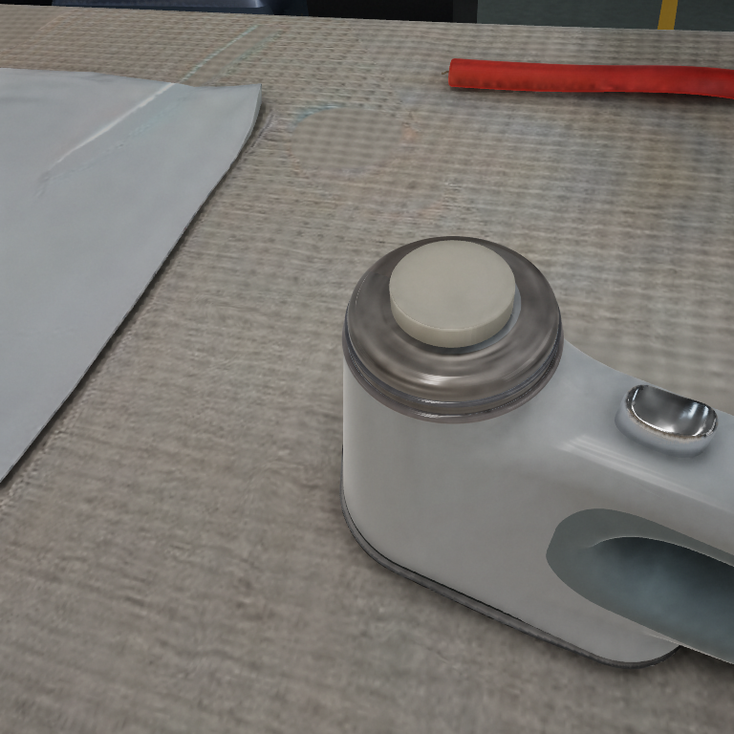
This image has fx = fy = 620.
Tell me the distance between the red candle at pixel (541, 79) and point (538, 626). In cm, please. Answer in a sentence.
The red candle at pixel (541, 79) and point (538, 626) sit about 31.5 cm from each other.
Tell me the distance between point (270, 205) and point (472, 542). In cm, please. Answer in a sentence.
Point (270, 205) and point (472, 542) sit about 22.7 cm from each other.
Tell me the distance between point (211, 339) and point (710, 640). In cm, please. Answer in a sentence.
Point (211, 339) and point (710, 640) sit about 22.1 cm from each other.
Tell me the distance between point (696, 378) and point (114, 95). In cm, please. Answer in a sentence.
Point (696, 378) and point (114, 95) sit about 39.7 cm from each other.
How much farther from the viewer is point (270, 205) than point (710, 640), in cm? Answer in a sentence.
Subtracting the depth of point (710, 640) from that of point (270, 205) gives 17.4 cm.
